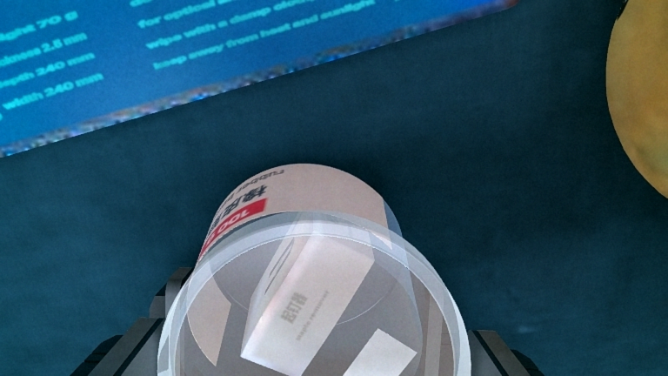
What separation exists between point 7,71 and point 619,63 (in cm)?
20.3

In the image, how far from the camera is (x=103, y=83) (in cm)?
18.9

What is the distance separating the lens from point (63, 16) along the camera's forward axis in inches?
7.06

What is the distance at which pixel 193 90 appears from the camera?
190 millimetres

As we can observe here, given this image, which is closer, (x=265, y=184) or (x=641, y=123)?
(x=641, y=123)

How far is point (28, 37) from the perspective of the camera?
182 millimetres

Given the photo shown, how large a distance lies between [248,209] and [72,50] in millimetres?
86

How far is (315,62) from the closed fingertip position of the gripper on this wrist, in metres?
0.099

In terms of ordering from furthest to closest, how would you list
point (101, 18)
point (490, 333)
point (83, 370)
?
point (101, 18) → point (490, 333) → point (83, 370)

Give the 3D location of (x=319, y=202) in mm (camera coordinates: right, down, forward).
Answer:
(-5, 5, 170)

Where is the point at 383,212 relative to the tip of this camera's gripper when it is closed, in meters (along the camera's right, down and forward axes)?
(0.023, -0.037, 0.043)

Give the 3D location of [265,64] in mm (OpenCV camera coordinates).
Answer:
(-25, -44, 186)

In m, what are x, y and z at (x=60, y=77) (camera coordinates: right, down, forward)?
(-0.099, -0.040, 0.188)

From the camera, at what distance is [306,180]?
0.608 ft

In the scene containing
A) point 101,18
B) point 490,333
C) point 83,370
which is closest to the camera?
point 83,370

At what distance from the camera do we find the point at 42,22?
180mm

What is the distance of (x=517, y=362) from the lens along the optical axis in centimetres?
12.2

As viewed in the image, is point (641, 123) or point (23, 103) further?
point (23, 103)

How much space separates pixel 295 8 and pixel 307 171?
0.058m

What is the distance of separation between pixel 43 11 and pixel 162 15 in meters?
0.040

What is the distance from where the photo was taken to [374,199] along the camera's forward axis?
7.68 inches

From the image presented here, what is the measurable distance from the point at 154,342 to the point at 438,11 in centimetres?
13.8

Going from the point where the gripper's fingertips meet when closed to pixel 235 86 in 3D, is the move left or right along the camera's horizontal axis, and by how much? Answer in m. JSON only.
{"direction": "left", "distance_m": 0.031}

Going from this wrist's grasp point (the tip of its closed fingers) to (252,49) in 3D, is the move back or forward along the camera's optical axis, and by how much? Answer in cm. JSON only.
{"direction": "forward", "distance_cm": 3.6}

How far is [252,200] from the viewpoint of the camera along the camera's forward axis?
0.178 metres

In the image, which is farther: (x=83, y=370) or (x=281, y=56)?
(x=281, y=56)
